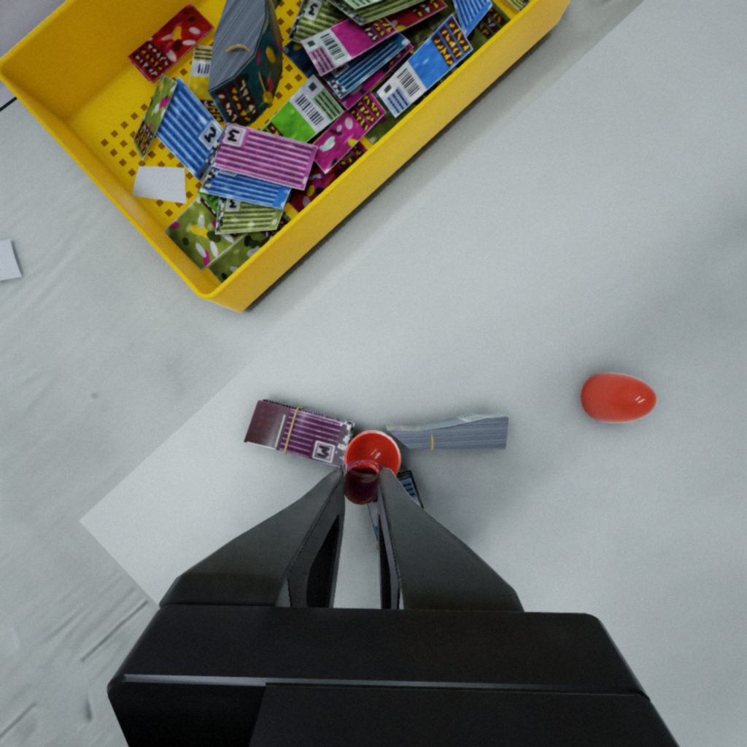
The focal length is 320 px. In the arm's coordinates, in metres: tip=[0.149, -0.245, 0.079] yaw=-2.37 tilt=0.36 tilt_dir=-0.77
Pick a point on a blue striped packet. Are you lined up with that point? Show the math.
Blue striped packet: at (187, 132)
Spot straight below the gripper: (365, 456)
Error right in the image ~ -0.094 m
Error up in the image ~ 0.173 m
Image right, in the arm's axes = (cos(yaw), sin(yaw)) = (cos(-2.37), sin(-2.37)) = (-0.717, -0.697)
Image up, in the arm's axes = (-sin(yaw), cos(yaw)) = (0.697, -0.717)
Move = error right * image right + error up * image up = -0.094 * (-0.717, -0.697) + 0.173 * (0.697, -0.717) = (0.188, -0.059) m
Goal = tip + move = (0.149, -0.245) + (0.188, -0.059) = (0.337, -0.304) m
Length of the move = sqrt(0.188**2 + (-0.059)**2) = 0.197 m
Lined up (within 0.02 m)? 0.197 >= 0.02, so no
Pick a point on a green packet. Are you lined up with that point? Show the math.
Green packet: at (156, 109)
Spot straight below the gripper: (365, 456)
Error right in the image ~ -0.109 m
Error up in the image ~ 0.184 m
Image right, in the arm's axes = (cos(yaw), sin(yaw)) = (cos(-2.37), sin(-2.37)) = (-0.717, -0.697)
Image up, in the arm's axes = (-sin(yaw), cos(yaw)) = (0.697, -0.717)
Move = error right * image right + error up * image up = -0.109 * (-0.717, -0.697) + 0.184 * (0.697, -0.717) = (0.206, -0.056) m
Goal = tip + move = (0.149, -0.245) + (0.206, -0.056) = (0.355, -0.301) m
Length of the move = sqrt(0.206**2 + (-0.056)**2) = 0.213 m
Lined up (within 0.02 m)? 0.213 >= 0.02, so no
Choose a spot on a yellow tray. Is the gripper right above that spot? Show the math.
Yellow tray: at (57, 64)
Spot straight below the gripper: (365, 456)
Error right in the image ~ -0.148 m
Error up in the image ~ 0.195 m
Image right, in the arm's axes = (cos(yaw), sin(yaw)) = (cos(-2.37), sin(-2.37)) = (-0.717, -0.697)
Image up, in the arm's axes = (-sin(yaw), cos(yaw)) = (0.697, -0.717)
Move = error right * image right + error up * image up = -0.148 * (-0.717, -0.697) + 0.195 * (0.697, -0.717) = (0.242, -0.037) m
Goal = tip + move = (0.149, -0.245) + (0.242, -0.037) = (0.391, -0.282) m
Length of the move = sqrt(0.242**2 + (-0.037)**2) = 0.245 m
Lined up (within 0.02 m)? 0.245 >= 0.02, so no
